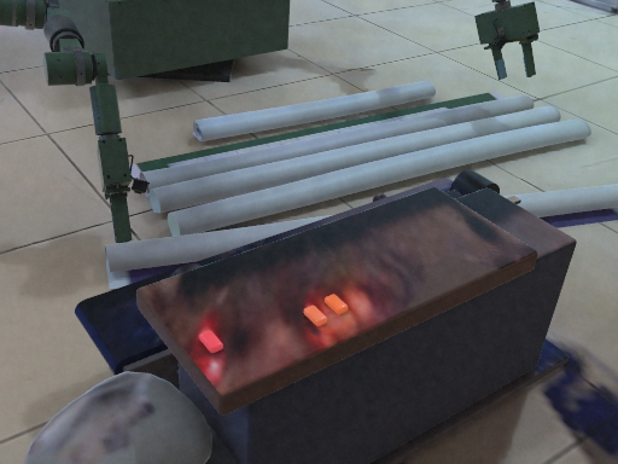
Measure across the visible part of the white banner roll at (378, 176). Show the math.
Real span ≈ 5.5 cm
Edges: (375, 160), (381, 186)
Span in pixels = √((381 − 375)² + (186 − 160)²) = 27 px
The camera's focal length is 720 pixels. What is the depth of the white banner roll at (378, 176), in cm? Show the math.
Distance = focal length × real span ÷ span in pixels = 720 × 5.5 ÷ 27 = 146.7 cm
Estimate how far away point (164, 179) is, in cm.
141.2
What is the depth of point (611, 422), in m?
0.999
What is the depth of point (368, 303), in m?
0.766
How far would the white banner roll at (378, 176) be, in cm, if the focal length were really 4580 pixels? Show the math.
Distance = focal length × real span ÷ span in pixels = 4580 × 5.5 ÷ 27 = 933.0 cm
